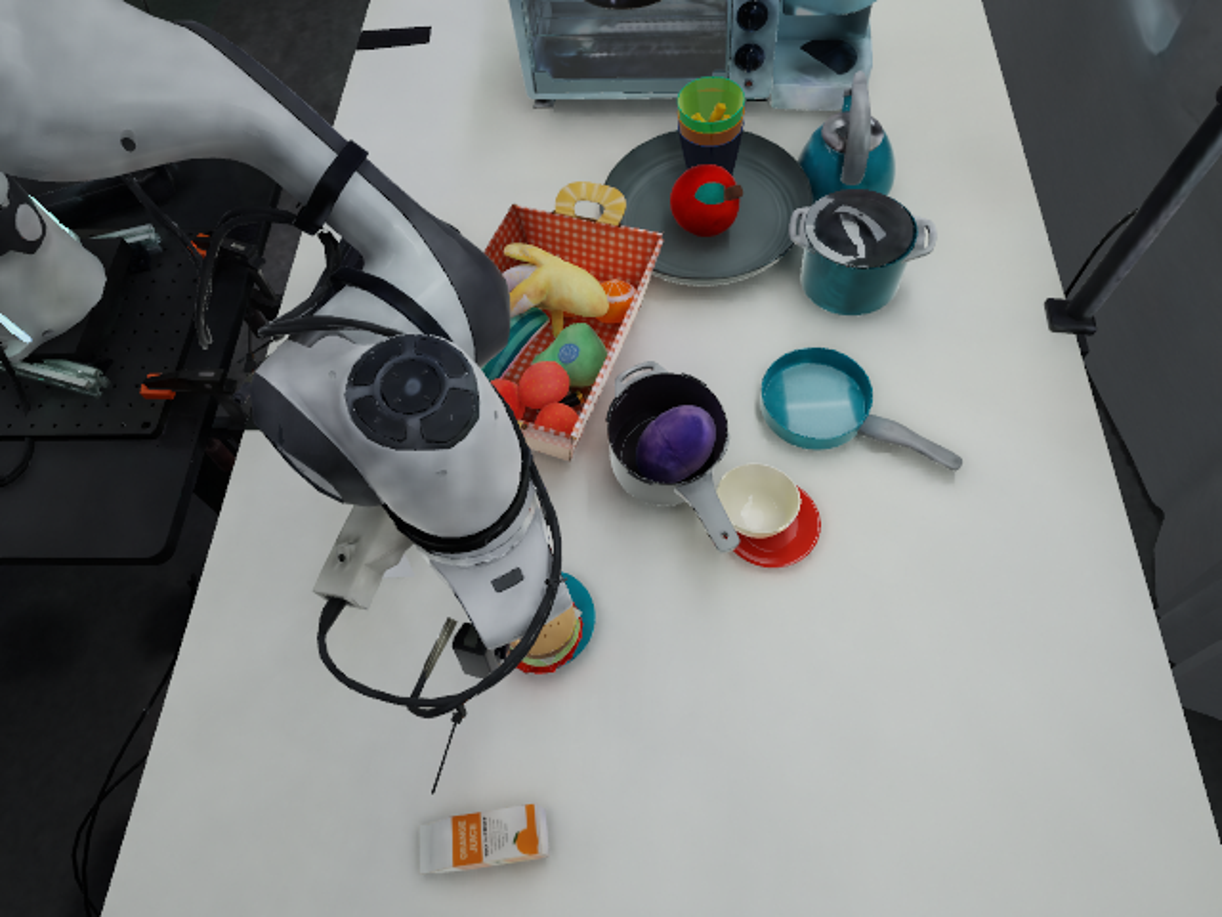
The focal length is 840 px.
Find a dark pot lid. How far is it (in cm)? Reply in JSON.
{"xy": [863, 214], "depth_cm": 88.1}
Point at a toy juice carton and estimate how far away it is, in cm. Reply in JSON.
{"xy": [442, 845], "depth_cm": 68.0}
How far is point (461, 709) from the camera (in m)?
0.511
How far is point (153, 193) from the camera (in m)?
1.081
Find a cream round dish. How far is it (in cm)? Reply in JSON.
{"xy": [749, 501], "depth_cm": 83.6}
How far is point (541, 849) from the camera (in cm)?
66.6
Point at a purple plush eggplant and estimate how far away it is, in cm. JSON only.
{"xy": [694, 430], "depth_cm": 79.7}
